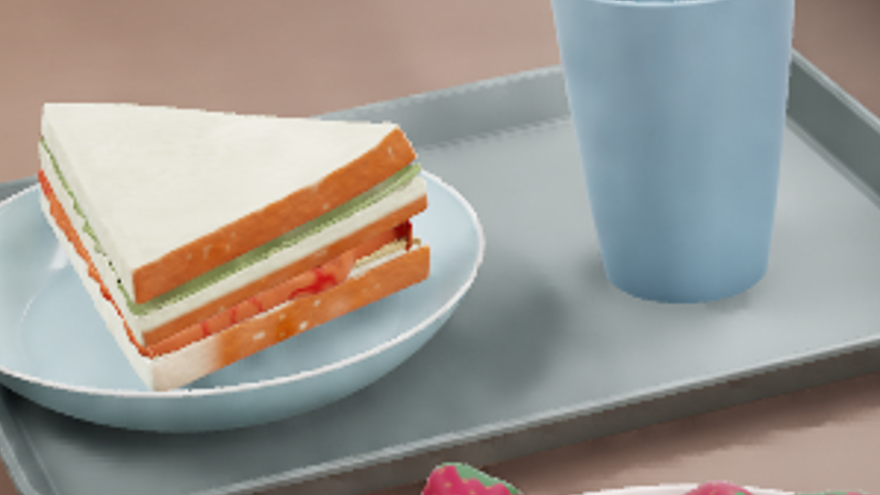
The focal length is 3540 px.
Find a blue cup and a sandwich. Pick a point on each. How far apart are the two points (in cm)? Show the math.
Blue cup: pixel (666, 54), depth ~ 112.8 cm
Sandwich: pixel (322, 216), depth ~ 114.3 cm
Offset across the image ~ 12.1 cm
Depth offset = 114.3 - 112.8 = 1.5 cm
Total distance = sqrt(offset across the image**2 + depth offset**2) = sqrt(12.1**2 + 1.5**2) = 12.2 cm
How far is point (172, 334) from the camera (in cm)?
111.0
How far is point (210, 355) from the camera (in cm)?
112.2
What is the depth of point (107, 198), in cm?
114.1
